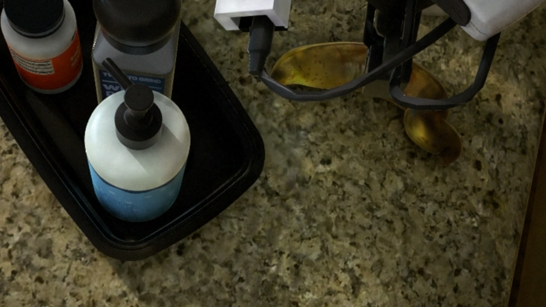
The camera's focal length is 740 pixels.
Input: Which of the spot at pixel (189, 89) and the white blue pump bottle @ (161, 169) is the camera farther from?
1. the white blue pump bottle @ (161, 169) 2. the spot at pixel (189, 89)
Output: 2. the spot at pixel (189, 89)
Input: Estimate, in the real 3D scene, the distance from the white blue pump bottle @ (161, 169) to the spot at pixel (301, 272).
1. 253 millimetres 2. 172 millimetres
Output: 2. 172 millimetres
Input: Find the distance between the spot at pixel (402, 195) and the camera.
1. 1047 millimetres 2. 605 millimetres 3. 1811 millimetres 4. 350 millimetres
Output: 2. 605 millimetres
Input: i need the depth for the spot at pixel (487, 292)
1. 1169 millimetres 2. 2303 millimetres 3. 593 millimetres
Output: 3. 593 millimetres
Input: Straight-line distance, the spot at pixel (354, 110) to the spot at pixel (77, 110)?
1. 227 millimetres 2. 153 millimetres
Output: 1. 227 millimetres
